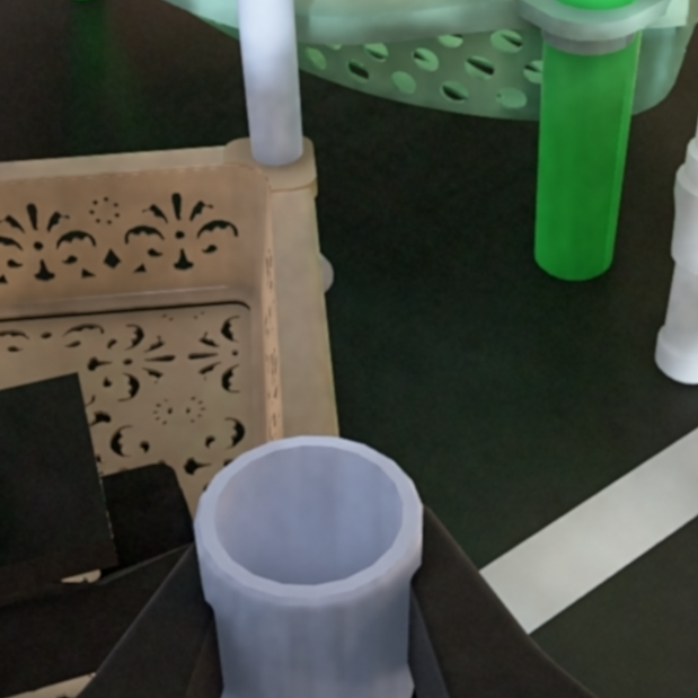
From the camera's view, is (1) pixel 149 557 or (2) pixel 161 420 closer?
(1) pixel 149 557

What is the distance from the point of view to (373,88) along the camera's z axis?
1.502 feet

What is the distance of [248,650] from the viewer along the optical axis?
9.6 centimetres

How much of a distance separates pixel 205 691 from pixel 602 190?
13.44 inches

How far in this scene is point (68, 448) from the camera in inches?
9.22

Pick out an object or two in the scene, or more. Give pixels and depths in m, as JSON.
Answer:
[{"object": "beige basket", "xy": [285, 246], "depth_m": 0.373}, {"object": "green corner rack", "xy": [604, 71], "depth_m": 0.378}]

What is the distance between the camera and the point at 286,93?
384 mm

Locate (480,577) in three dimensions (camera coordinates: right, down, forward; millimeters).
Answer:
(11, 18, 96)

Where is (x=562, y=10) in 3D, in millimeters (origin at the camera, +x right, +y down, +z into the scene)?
(67, -107, 367)

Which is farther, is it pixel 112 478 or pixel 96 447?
pixel 96 447

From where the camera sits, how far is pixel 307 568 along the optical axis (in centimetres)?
11.3

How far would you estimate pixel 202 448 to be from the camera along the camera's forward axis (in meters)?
0.375

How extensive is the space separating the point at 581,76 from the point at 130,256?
0.169 meters

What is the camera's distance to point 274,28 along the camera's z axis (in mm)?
368

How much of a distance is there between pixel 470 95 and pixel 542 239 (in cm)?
6.0

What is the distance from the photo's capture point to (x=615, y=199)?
417 mm

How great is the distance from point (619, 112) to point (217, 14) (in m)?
0.158

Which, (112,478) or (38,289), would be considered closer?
(112,478)
